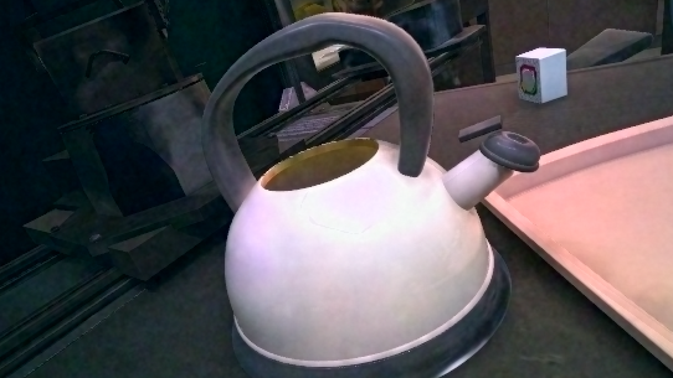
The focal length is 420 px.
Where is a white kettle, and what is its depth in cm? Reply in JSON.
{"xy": [329, 231], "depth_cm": 14.7}
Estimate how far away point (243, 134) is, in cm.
58.3
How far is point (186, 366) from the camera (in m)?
0.21
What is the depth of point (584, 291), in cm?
14.9
